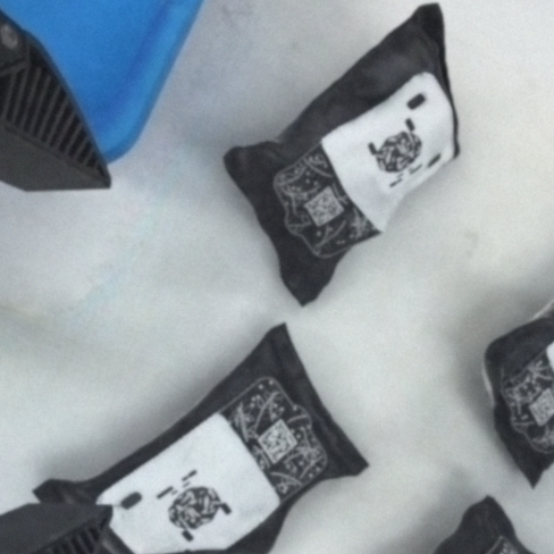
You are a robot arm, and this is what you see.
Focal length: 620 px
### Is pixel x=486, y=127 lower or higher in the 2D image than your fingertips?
Higher

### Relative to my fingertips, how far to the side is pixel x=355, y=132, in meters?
Right 0.072 m

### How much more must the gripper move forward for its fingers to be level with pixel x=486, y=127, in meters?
About 0.179 m

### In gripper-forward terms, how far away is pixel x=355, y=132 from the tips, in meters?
About 0.098 m

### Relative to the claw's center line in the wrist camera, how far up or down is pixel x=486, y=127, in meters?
Up 0.124 m

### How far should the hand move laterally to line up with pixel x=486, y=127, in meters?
Right 0.140 m

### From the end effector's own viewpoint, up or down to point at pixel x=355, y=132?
Up

